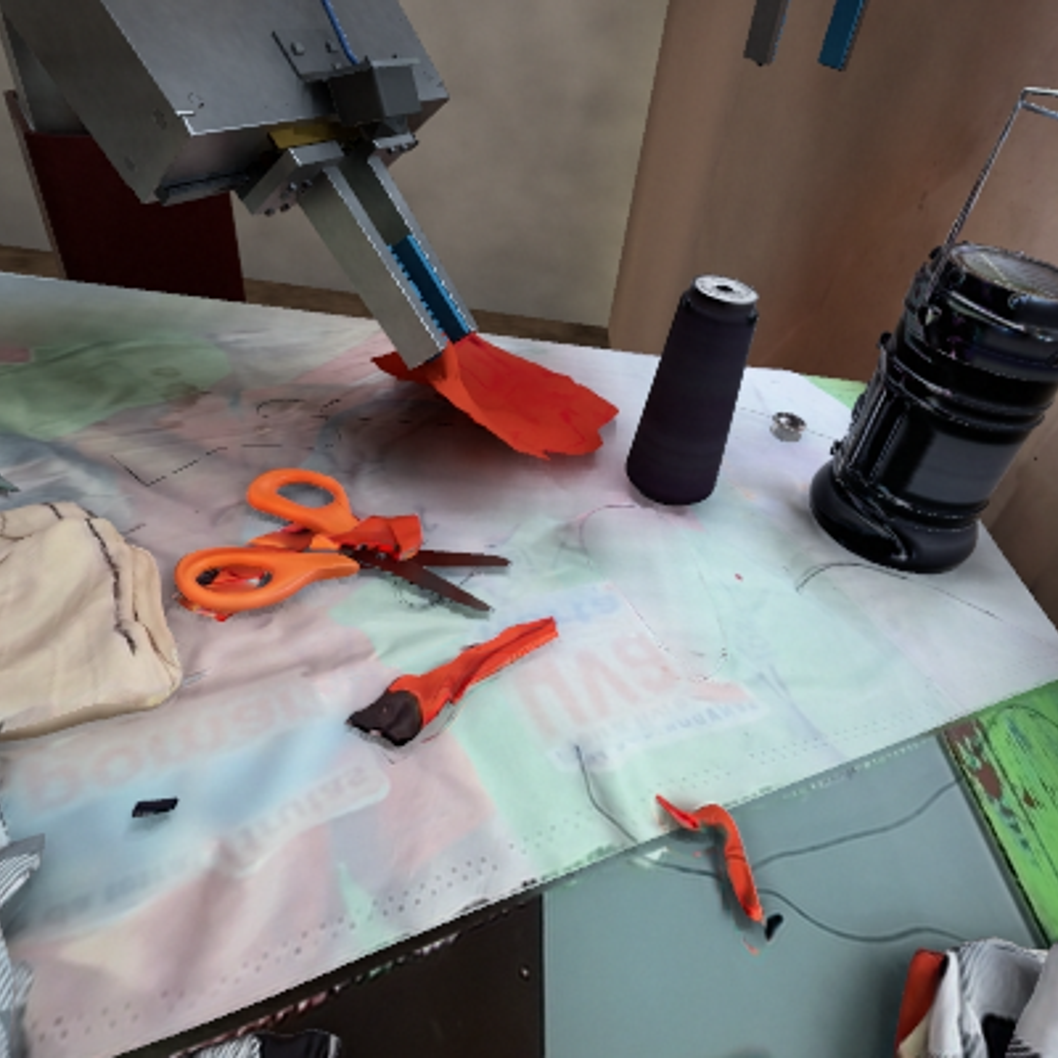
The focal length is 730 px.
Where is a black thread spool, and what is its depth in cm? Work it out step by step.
Location: (665, 440)
Opposite edges: (660, 504), (735, 280)
Span in the image = √((735 − 660)² + (504 − 280)²) = 236 px
Physical span ≈ 11.6 cm
Depth = focal length × physical span / span in the image = 730 × 11.6 / 236 = 35.9 cm
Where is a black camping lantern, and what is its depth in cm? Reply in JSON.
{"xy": [940, 474], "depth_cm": 35.1}
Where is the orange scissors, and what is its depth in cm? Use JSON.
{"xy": [416, 569], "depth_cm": 31.5}
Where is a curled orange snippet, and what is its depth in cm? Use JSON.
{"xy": [747, 897], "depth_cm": 23.0}
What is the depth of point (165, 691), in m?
0.251
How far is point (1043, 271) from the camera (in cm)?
33.9
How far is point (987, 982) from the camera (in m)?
0.199
